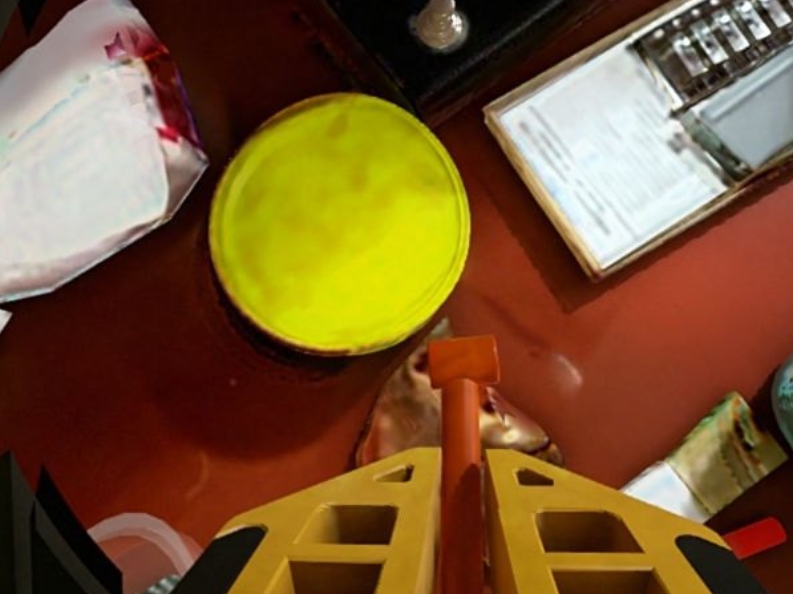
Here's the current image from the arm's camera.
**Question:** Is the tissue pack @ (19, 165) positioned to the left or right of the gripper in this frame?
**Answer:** Left, no doubt.

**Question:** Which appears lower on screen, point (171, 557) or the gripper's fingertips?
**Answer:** Point (171, 557) is lower in the image.

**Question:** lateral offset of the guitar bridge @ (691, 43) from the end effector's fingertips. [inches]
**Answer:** Just about 3.8 inches to the right.

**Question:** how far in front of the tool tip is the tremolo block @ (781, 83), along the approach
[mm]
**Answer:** 179 millimetres in the pointing direction.

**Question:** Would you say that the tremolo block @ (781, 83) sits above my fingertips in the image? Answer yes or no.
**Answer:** Yes.

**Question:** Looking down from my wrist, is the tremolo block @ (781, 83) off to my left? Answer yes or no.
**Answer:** No.

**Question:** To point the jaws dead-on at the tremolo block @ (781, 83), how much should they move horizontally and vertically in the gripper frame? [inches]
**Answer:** The gripper should go 5.2 inches to the right and 1.4 inches up.

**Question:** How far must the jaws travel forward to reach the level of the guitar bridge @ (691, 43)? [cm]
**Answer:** 19.3 centimetres in the pointing direction.

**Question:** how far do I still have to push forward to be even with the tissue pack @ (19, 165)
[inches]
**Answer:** 5.2 inches or so.

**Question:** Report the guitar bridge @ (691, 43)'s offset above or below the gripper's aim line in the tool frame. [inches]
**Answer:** The gripper's vertical error to the guitar bridge @ (691, 43), expressed in its own frame, is 1.9 inches up.

